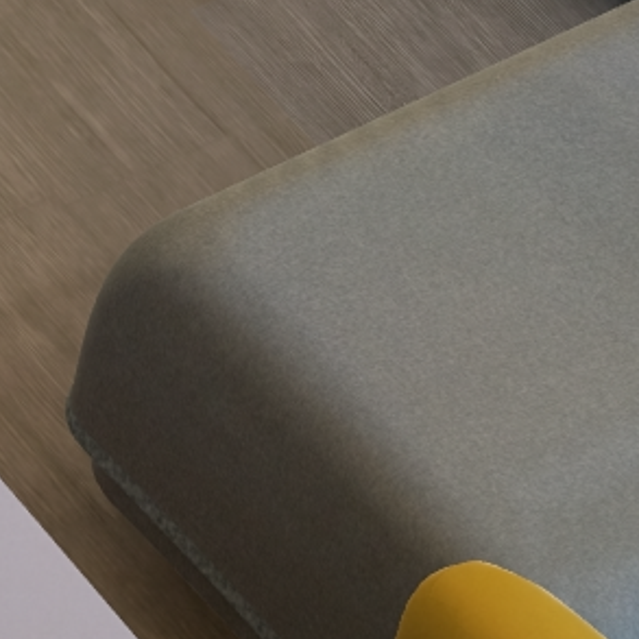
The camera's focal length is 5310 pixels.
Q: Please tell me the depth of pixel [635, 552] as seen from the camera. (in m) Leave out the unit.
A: 4.00
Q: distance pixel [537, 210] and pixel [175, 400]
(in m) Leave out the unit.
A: 0.33
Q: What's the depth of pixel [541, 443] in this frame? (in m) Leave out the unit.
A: 4.05
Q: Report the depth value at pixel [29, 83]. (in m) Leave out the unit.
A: 4.70
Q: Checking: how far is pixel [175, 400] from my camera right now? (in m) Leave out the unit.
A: 4.16
